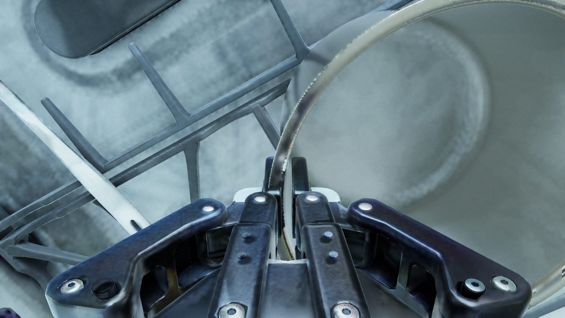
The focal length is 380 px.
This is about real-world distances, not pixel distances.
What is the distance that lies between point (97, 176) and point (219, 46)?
0.14 metres

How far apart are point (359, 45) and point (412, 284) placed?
0.267ft

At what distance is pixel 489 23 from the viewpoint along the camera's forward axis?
18.5 cm

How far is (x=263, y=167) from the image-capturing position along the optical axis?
36.9cm

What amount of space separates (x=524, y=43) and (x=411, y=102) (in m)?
0.08

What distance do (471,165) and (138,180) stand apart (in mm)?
297

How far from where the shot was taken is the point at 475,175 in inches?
9.93

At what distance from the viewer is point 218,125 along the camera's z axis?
0.28m

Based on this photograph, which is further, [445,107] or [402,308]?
[445,107]

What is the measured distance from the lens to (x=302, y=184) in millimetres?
152

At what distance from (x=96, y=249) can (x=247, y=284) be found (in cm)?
34.5

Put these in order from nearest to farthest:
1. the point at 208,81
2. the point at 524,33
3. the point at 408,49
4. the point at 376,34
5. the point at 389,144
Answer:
the point at 376,34 < the point at 524,33 < the point at 408,49 < the point at 389,144 < the point at 208,81

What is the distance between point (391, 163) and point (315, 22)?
13.7 cm

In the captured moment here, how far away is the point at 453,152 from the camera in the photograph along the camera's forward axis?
0.27 metres

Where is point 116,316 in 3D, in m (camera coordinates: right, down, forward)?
(-0.041, 0.039, 0.093)

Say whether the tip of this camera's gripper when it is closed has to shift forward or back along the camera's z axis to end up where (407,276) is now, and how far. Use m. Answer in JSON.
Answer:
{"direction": "back", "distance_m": 0.064}

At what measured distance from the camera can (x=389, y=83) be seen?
0.797 feet

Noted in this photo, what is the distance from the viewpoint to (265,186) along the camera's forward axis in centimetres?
15.1

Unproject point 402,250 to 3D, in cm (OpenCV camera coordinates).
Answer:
(3.8, 2.9, 11.9)

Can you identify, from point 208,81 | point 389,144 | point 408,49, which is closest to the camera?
point 408,49

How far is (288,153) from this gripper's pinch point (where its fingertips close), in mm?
40

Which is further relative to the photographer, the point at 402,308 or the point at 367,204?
the point at 367,204

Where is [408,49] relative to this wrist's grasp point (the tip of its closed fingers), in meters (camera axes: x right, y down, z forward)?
(0.077, -0.077, 0.052)

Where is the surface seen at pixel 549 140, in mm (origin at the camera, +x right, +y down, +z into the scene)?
(143, -10, 203)

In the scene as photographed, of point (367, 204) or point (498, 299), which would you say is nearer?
point (498, 299)

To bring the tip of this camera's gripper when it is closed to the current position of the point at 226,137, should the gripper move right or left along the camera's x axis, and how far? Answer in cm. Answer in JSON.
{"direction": "left", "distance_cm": 5.5}

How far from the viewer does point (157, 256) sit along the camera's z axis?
0.11 metres
